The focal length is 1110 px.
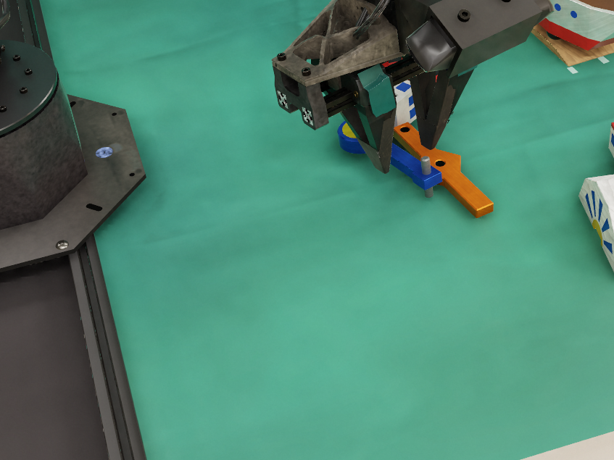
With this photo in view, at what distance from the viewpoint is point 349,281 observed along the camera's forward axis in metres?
0.714

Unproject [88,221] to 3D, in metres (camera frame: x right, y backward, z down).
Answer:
(-0.148, -0.743, -0.006)

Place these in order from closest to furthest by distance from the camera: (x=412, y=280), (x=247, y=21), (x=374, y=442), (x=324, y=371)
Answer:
(x=374, y=442)
(x=324, y=371)
(x=412, y=280)
(x=247, y=21)

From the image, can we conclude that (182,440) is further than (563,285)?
No

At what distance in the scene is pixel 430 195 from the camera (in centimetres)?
76.6

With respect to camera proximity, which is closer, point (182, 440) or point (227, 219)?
point (182, 440)

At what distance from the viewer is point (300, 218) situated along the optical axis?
30.11 inches

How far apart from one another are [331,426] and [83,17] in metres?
0.522

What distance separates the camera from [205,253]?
0.746 m

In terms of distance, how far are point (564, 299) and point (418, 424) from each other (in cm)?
13.2

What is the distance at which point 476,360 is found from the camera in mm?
656

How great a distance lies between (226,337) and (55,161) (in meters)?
0.176

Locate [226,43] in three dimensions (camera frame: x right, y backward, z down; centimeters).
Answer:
(-6.9, -94.3, -16.0)

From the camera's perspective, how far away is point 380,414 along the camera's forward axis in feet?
2.073

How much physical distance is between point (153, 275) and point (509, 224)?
0.784ft

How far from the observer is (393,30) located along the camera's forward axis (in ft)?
2.206

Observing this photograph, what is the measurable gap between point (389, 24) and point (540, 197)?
171 millimetres

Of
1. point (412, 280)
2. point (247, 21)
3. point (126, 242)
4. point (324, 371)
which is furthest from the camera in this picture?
point (247, 21)

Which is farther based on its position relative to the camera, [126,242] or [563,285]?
[126,242]

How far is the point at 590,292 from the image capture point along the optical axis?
689 millimetres

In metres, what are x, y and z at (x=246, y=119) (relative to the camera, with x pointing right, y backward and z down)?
(-0.047, -0.857, -0.086)

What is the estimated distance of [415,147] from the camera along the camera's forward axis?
2.620 ft

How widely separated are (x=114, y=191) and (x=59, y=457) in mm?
207
